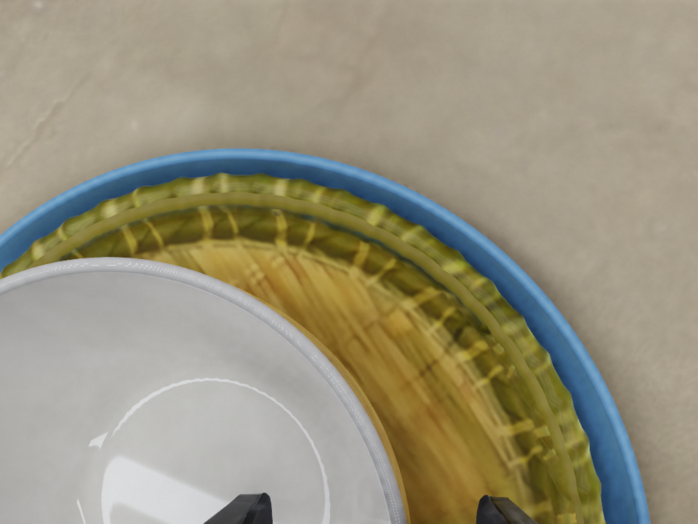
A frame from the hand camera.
How far do the fingertips need to slide left or right to match up with pixel [41, 160], in inches?
left by 3.9
Pixel [576, 269]: still ahead of the fingertips after they advance 5 inches in the direction they face?
Nope
Is pixel [622, 424] inside 2 inches of the manipulator's finger tips?
Nope
how far till the fingertips are even with pixel [41, 160]
(in inches)
4.7
Is pixel [576, 269] positioned to the left or right of the gripper in this frame?
right
